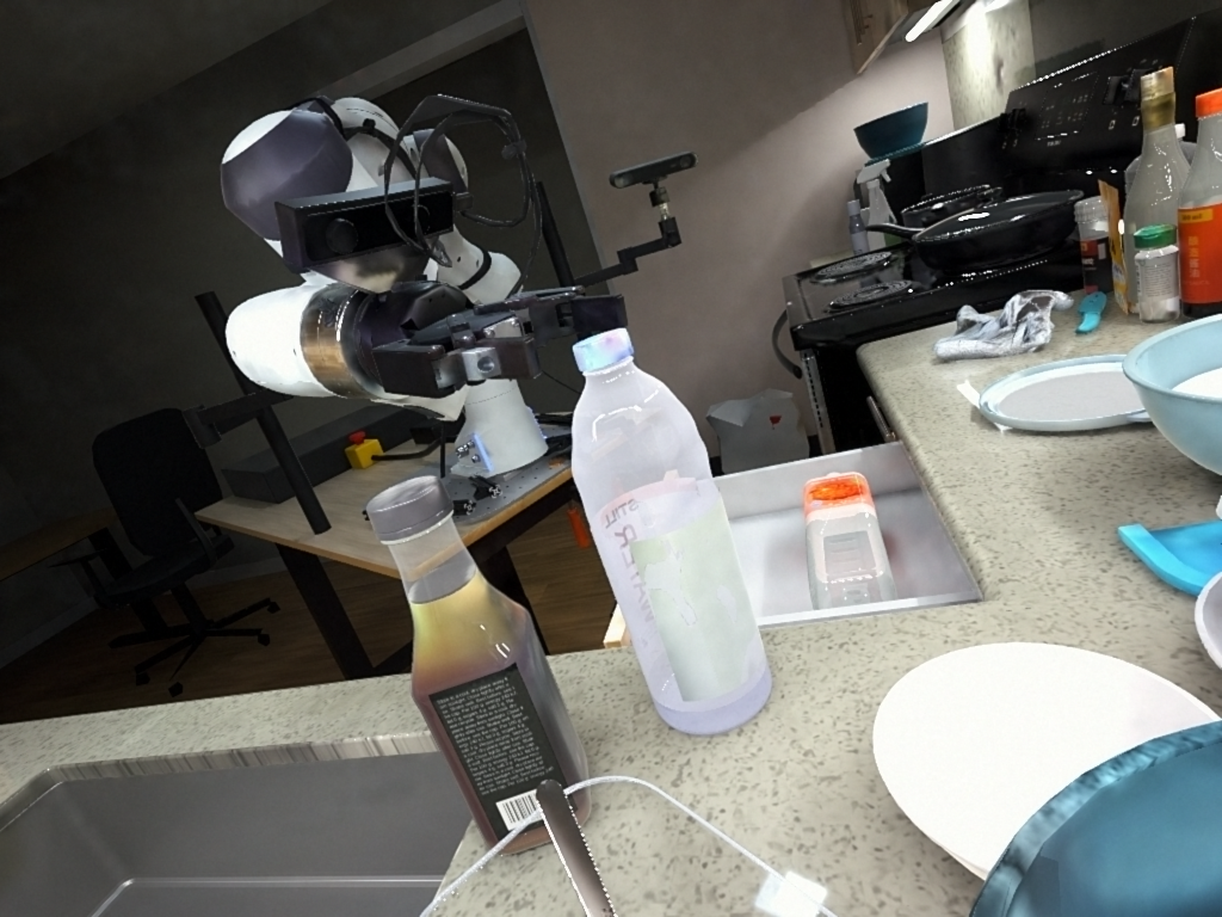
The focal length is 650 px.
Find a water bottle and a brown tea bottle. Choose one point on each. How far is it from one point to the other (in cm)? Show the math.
Water bottle: at (695, 629), depth ~ 37.9 cm
Brown tea bottle: at (487, 707), depth ~ 33.7 cm
Gap in the image plane ~ 11.7 cm
Depth gap = 37.9 - 33.7 = 4.2 cm
Total distance = sqrt(gap in the image plane**2 + depth gap**2) = sqrt(11.7**2 + 4.2**2) = 12.4 cm
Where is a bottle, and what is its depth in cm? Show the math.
Pixel: (838, 560)
Edge pixels: (805, 544), (881, 535)
Apparent size = sqrt((881 - 805)**2 + (544 - 535)**2) = 77 px
Actual size ~ 7.5 cm
Depth = focal length * actual size / apparent size = 650 * 7.5 / 77 = 63.3 cm
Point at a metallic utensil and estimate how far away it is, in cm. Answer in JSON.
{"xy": [594, 896], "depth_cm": 25.8}
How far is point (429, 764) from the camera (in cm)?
51.7
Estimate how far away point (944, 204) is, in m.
1.362
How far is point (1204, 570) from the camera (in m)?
0.403
